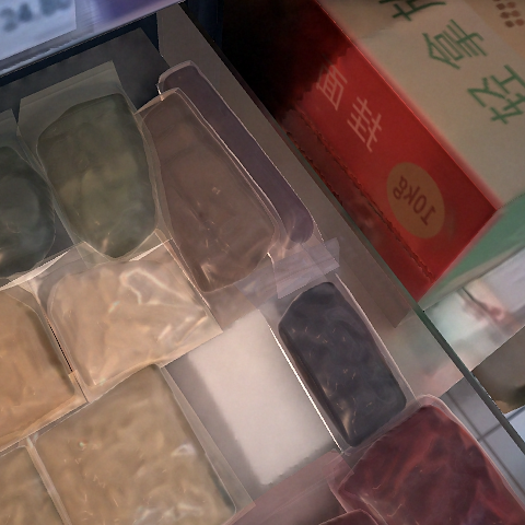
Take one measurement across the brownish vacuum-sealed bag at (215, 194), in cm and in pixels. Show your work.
Real span ≈ 8.2 cm
Edges: (164, 231), (246, 173)
Span in pixels = √((246 − 164)² + (231 − 173)²) = 100 px
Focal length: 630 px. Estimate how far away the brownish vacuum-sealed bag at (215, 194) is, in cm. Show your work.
Depth = focal length × real span ÷ span in pixels = 630 × 8.2 ÷ 100 = 51.7 cm
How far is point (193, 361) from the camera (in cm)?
49.4
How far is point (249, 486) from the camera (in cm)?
45.6
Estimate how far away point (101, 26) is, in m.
0.23
